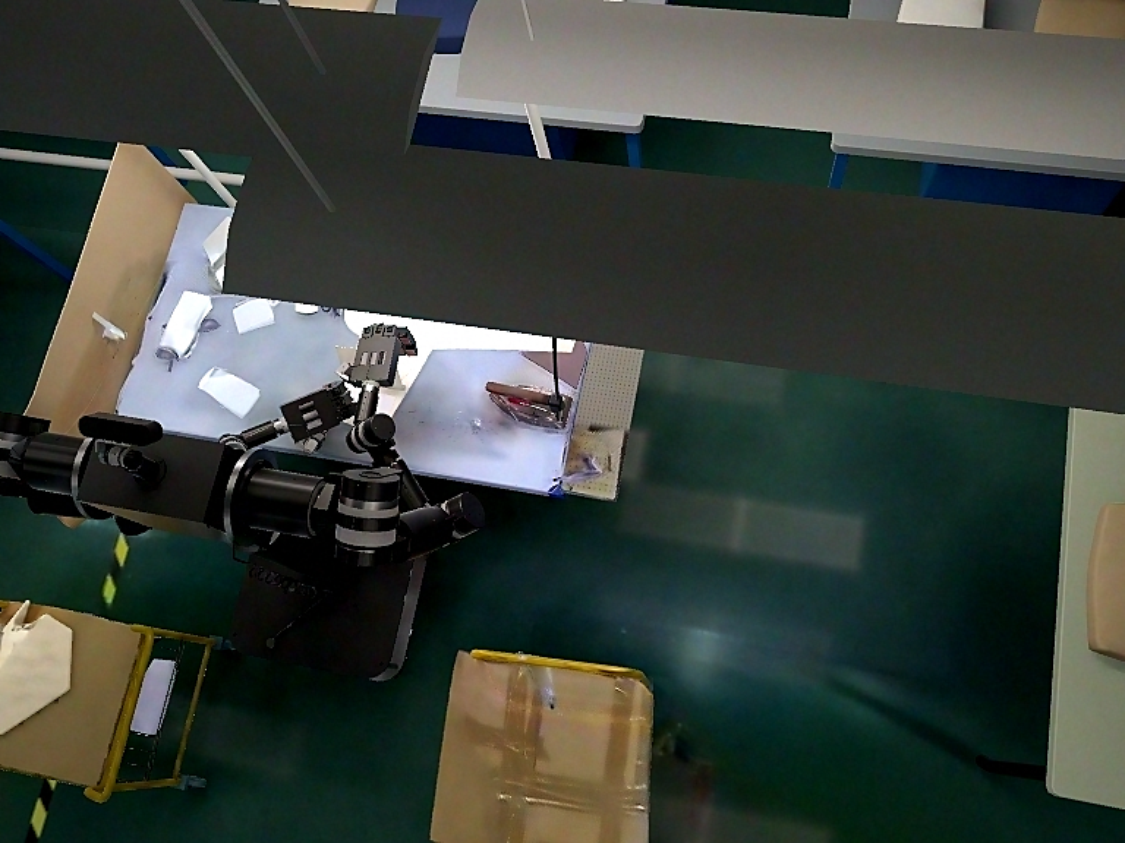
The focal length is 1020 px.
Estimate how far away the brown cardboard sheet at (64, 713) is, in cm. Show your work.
Real size ≈ 46.7 cm
Opposite edges: (50, 776), (87, 615)
Size in pixels = √((87 − 50)² + (776 − 615)²) = 165 px
Depth = focal length × real size ÷ size in pixels = 1020 × 46.7 ÷ 165 = 288.7 cm
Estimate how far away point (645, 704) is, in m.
2.794
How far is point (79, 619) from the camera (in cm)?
307.9
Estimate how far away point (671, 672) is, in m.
3.347
